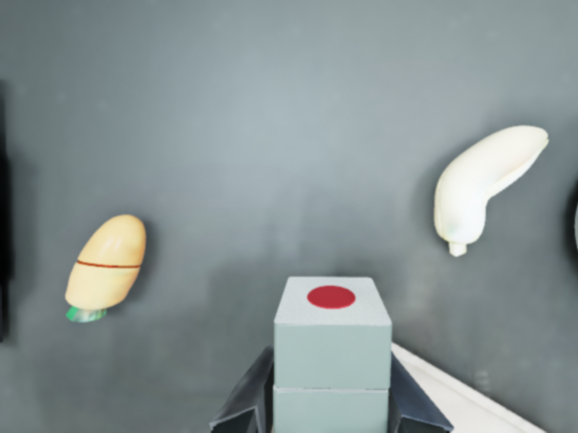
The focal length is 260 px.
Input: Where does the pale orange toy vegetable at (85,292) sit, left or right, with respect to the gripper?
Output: Left, no doubt.
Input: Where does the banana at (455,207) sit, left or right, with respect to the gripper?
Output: Right, no doubt.
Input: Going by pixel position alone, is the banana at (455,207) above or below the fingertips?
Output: In the frame, the banana at (455,207) is above the fingertips.
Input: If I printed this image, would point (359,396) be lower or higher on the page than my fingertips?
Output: Point (359,396) is lower in the image.
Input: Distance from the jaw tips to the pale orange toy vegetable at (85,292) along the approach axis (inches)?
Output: 1.6 in along the approach axis.
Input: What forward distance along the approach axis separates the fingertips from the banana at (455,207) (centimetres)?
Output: Estimated 5.5 cm.
